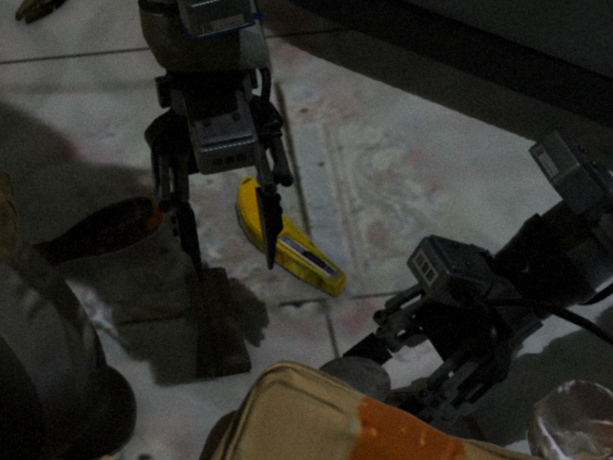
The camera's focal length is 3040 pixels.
Euclidean the dark grey block @ [213, 307]–the spot at pixel [604, 211] (m): 0.33
the spot at pixel [604, 211] z-depth (m): 2.02
estimated 3D distance, the yellow utility knife @ [320, 269] to the spot at pixel [230, 330] (m): 0.09
dist the spot at pixel [273, 110] to the spot at pixel [477, 56] (m): 0.29
the yellow utility knife @ [320, 269] camera distance (m): 2.23
far object the spot at pixel [56, 436] vs the dark grey block @ [213, 307]: dark grey block @ [213, 307]
the spot at pixel [273, 110] camera depth (m): 2.08
